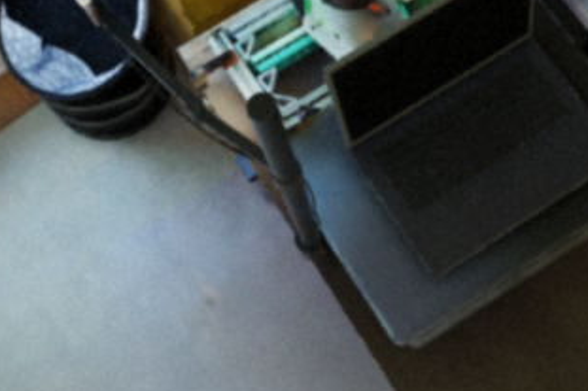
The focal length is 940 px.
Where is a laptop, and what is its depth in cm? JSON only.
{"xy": [430, 146], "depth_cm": 146.9}
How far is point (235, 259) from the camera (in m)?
2.396
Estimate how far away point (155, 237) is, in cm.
242.4
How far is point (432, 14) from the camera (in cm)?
129.0
